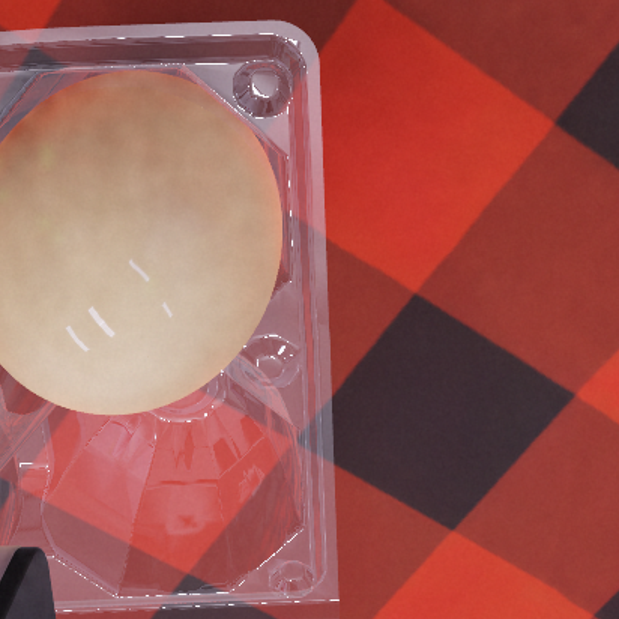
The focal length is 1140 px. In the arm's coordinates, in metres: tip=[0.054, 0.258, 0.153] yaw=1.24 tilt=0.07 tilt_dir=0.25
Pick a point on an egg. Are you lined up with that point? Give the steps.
Egg: pixel (143, 310)
Where the gripper would land: (325, 187)
Gap right in the picture ≈ -0.023 m
Gap up in the picture ≈ 0.012 m, after correcting for the viewing angle (in raw pixels, the point is below the landing spot)
Picture right, in the arm's axes = (cos(yaw), sin(yaw)) = (cos(1.24), sin(1.24)) = (0.325, 0.946)
Picture up, in the arm's axes = (-sin(yaw), cos(yaw)) = (-0.946, 0.325)
Move = gap right · picture right + gap up · picture up = -0.023 · (0.325, 0.946) + 0.012 · (-0.946, 0.325) = (-0.019, -0.018) m
Goal = tip + move = (0.054, 0.258) + (-0.019, -0.018) = (0.035, 0.240) m
Distance to move = √((-0.019)² + (-0.018)²) = 0.026 m
Lined up (within 0.02 m)? 0.026 ≥ 0.02, so no
